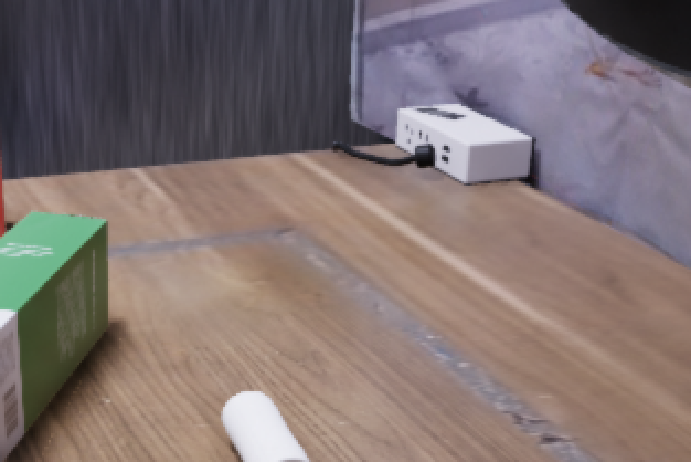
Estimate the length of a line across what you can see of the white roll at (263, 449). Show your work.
True size ~ 2.9 cm
Edge pixels: (244, 461), (291, 433)
Apparent size = sqrt((291 - 244)**2 + (461 - 433)**2) = 55 px
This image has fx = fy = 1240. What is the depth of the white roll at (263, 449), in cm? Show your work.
Distance = focal length * true size / apparent size = 1240 * 2.9 / 55 = 65.4 cm
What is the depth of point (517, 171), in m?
1.186
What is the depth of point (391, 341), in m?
0.844
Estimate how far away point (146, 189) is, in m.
1.144
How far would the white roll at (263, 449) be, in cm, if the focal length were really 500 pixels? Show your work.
Distance = focal length * true size / apparent size = 500 * 2.9 / 55 = 26.4 cm
